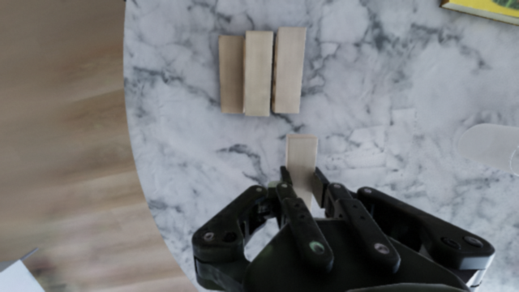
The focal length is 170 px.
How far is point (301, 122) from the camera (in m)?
0.208
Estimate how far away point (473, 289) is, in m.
0.075
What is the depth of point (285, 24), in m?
0.178
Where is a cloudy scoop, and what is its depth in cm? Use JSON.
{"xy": [493, 139], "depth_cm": 18.0}
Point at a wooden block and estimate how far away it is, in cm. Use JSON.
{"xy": [288, 73], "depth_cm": 16.2}
